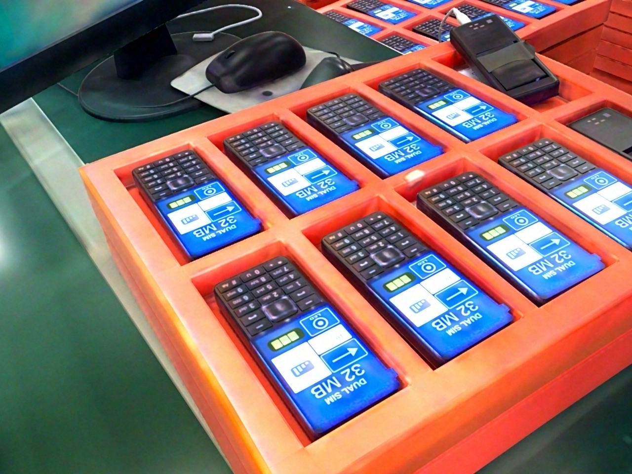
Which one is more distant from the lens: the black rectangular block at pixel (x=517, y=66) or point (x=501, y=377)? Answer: The black rectangular block at pixel (x=517, y=66)
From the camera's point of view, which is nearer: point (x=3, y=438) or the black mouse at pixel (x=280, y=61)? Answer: Point (x=3, y=438)
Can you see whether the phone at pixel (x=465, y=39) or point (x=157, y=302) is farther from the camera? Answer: The phone at pixel (x=465, y=39)
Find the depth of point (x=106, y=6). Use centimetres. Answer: 62.1 centimetres
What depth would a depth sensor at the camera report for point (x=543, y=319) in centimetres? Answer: 32.4 centimetres
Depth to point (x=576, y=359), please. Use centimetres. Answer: 34.0 centimetres
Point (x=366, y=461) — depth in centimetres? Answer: 27.0 centimetres
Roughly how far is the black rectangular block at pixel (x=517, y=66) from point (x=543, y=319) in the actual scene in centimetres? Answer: 27.2 centimetres
